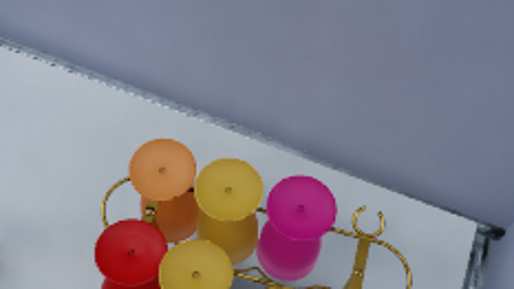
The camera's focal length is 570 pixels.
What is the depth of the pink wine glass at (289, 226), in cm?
59.9
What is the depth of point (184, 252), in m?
0.584
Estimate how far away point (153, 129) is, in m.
1.065
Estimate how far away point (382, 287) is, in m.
0.917
